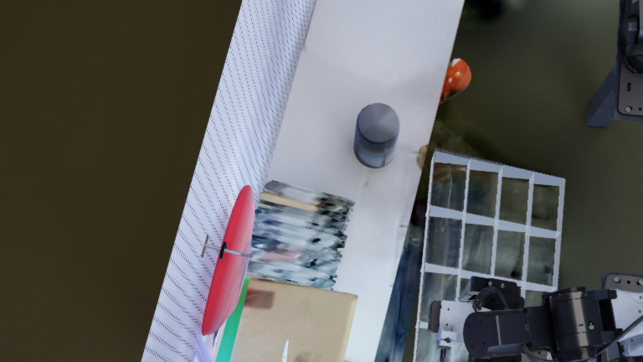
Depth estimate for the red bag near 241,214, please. Maybe 6.1 ft.
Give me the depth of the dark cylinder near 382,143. It's about 7.2 ft away.
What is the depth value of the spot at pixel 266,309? It's 7.0 ft away.
